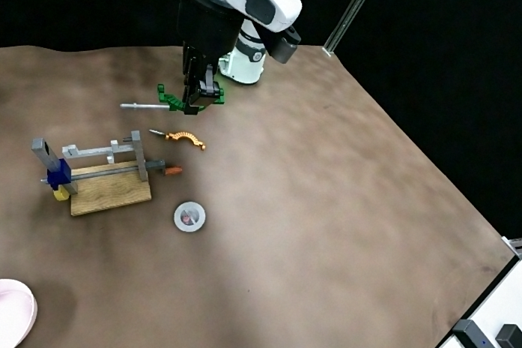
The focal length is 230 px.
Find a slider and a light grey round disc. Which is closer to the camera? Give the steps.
Slider: at (57, 178), depth ≈ 43.5 cm
Light grey round disc: at (189, 208), depth ≈ 57.0 cm
Comparison: 43.5 < 57.0
Closer to the camera: slider
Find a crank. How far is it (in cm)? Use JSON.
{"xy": [133, 168], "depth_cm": 51.8}
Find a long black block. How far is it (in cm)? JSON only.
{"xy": [510, 334], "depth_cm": 60.0}
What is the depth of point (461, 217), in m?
0.836
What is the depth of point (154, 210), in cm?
55.2
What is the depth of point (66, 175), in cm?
44.0
